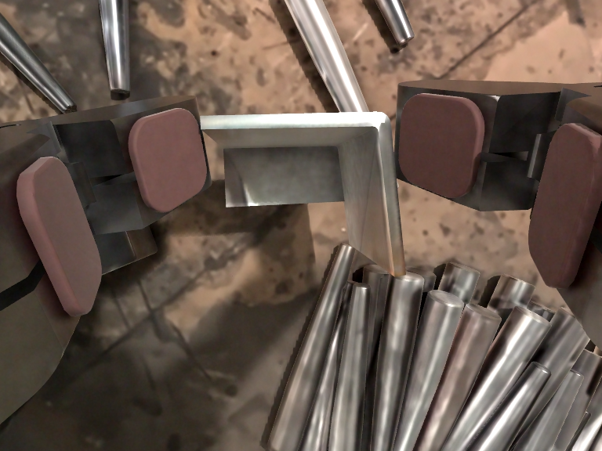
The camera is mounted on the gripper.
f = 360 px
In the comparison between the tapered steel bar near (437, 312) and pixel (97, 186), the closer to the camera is pixel (97, 186).
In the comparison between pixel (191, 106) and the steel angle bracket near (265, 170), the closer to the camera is pixel (191, 106).
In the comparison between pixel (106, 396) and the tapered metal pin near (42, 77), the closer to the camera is the tapered metal pin near (42, 77).
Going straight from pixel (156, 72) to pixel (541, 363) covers 31.4 cm.
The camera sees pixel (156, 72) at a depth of 23.9 cm.
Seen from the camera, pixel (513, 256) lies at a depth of 26.4 cm.
